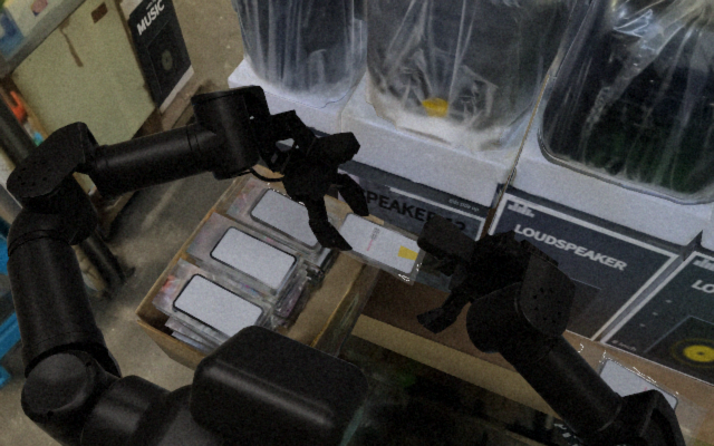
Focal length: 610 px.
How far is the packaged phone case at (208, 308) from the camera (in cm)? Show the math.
True size ≈ 9.9 cm
Endpoints: (198, 328), (223, 281)
Size in pixels = √((223 − 198)² + (328 − 281)²) = 53 px
Distance = focal length × true size ÷ size in pixels = 610 × 9.9 ÷ 53 = 113.9 cm
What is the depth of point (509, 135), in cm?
100.2
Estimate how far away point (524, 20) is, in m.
0.777
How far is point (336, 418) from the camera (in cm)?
52.0
